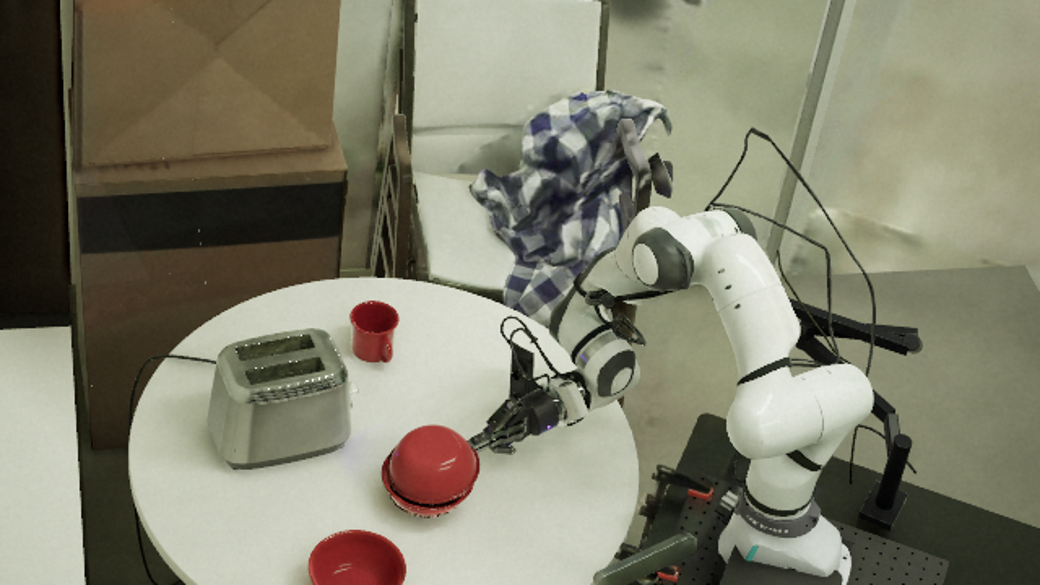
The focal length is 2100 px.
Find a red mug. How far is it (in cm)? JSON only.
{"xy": [377, 348], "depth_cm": 391.2}
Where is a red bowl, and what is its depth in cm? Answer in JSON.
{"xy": [421, 468], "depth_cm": 358.9}
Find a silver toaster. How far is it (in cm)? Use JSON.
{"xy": [280, 416], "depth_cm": 363.0}
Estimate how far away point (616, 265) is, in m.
3.533
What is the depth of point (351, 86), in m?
4.712
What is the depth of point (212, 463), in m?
3.706
